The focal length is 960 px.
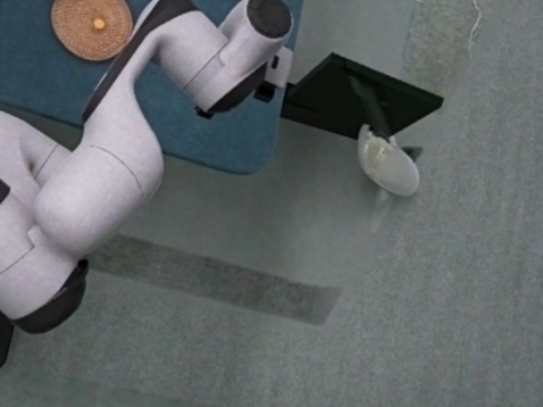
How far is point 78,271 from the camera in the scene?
1.19m

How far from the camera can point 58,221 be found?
111.3 centimetres

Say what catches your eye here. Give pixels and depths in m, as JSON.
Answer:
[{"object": "brown woven round coaster", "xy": [77, 27], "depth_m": 1.895}]

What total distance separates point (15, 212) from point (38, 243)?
4.6cm

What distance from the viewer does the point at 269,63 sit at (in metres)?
1.47

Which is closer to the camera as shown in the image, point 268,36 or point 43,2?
point 268,36

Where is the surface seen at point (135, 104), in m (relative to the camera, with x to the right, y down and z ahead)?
(-0.173, -0.126, 1.227)

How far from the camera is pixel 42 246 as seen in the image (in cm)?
114.2

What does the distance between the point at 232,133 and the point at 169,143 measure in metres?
0.13

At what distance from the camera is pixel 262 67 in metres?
1.36

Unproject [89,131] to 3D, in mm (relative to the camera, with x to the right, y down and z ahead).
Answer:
(-228, -90, 1204)

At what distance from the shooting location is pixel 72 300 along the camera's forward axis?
117.0 centimetres

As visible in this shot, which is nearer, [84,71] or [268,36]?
[268,36]

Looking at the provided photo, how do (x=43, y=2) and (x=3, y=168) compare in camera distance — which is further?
(x=43, y=2)

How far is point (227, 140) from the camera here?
196.6 cm

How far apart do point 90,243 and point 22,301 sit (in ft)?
0.37

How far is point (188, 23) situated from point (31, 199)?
32.5 cm

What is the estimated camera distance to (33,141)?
4.725 feet
